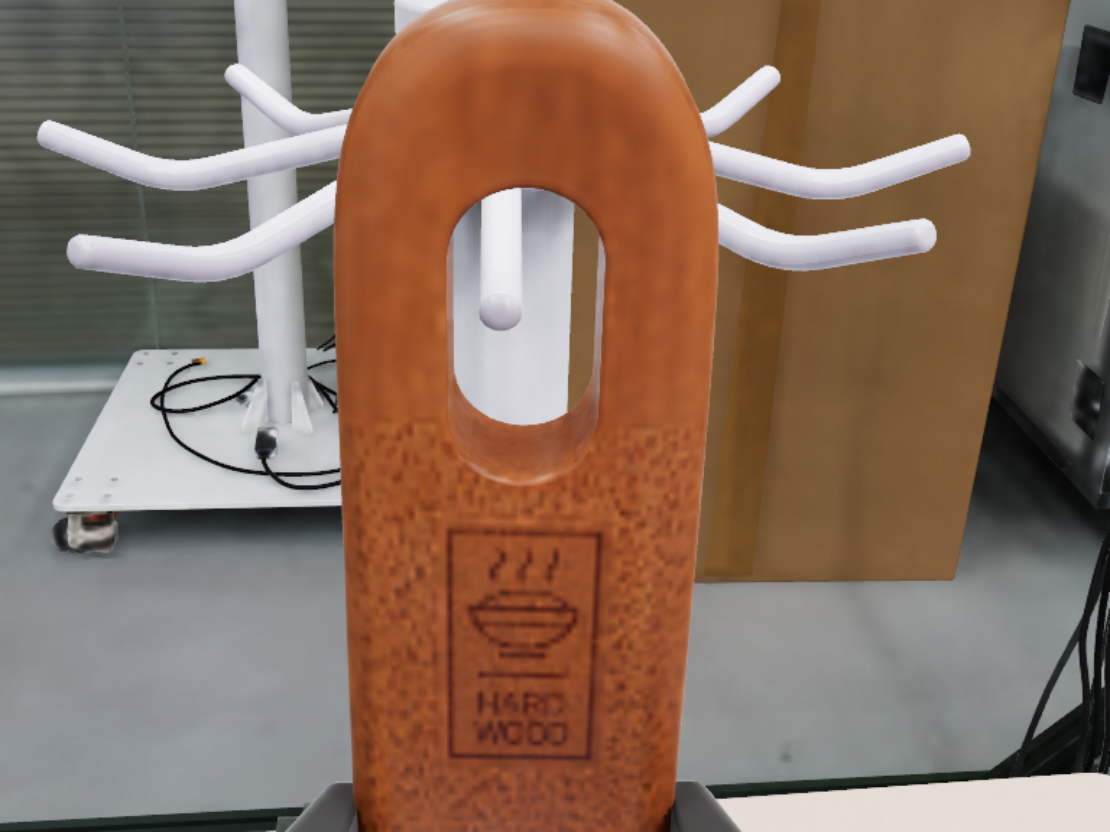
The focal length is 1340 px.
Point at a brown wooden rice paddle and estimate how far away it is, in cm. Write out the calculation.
Position in the image: (467, 626)
Edge pixels: (338, 416), (707, 416)
Apparent size = 707 − 338 = 369 px
Real size ≈ 2.5 cm
Distance = focal length × real size / apparent size = 1340 × 2.5 / 369 = 9.1 cm
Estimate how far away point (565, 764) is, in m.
0.101
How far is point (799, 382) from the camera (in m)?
2.030
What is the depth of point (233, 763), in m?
1.687
